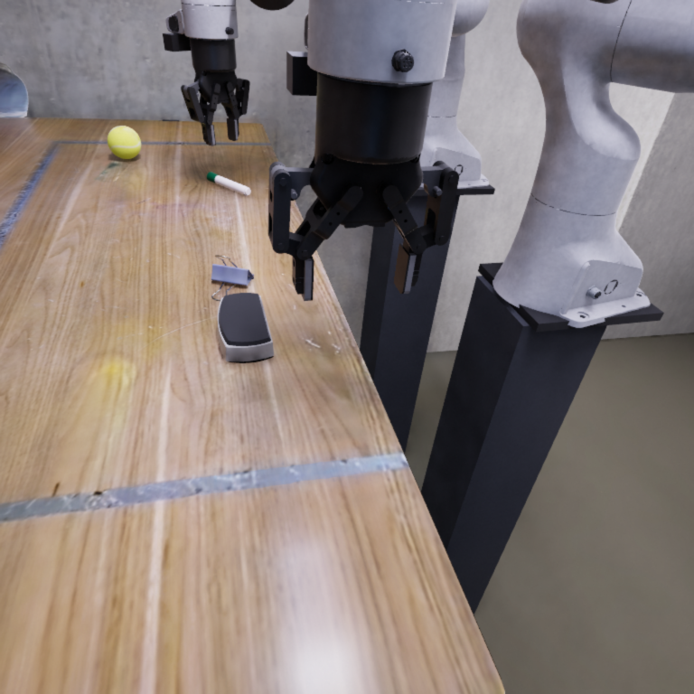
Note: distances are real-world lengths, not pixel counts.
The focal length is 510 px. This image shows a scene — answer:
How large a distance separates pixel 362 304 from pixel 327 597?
1550 mm

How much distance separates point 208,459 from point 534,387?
512mm

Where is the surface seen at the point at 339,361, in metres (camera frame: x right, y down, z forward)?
(-0.009, 0.017, 0.583)

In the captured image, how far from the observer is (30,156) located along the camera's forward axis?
3.487ft

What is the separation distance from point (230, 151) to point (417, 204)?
469 mm

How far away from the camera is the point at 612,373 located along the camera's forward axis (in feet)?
6.785

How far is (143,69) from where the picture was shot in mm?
1304

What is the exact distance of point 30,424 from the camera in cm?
47.1

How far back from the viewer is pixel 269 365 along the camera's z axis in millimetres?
568

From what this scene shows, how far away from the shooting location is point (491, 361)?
767mm

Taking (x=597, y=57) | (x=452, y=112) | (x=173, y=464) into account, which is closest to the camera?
(x=173, y=464)

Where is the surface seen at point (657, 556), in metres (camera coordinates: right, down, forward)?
(0.860, 0.579, 1.401)

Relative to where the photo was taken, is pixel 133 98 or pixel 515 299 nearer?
pixel 515 299

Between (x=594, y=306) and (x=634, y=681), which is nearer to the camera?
(x=594, y=306)

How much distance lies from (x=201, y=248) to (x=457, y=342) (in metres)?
1.468

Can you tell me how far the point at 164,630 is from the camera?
336 millimetres

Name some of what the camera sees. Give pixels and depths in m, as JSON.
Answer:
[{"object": "grey paper clamp", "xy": [236, 277], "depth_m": 0.694}, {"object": "yellow tennis ball", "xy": [118, 137], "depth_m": 1.048}, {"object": "whiteboard eraser", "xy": [240, 317], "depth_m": 0.592}]

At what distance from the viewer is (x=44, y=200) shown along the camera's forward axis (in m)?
0.888
